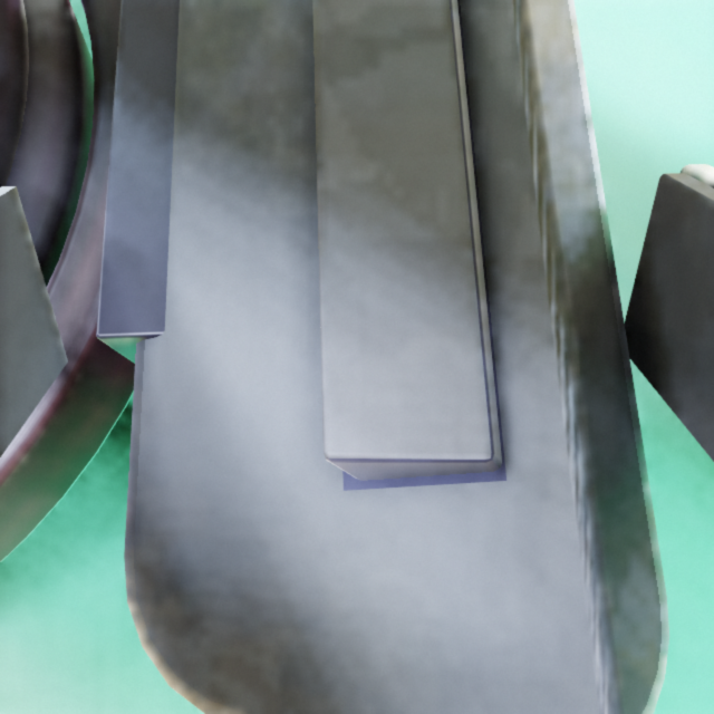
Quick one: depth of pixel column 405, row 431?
approx. 6.6 cm
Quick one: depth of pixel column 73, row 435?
approx. 11.3 cm
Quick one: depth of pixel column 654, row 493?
approx. 17.7 cm
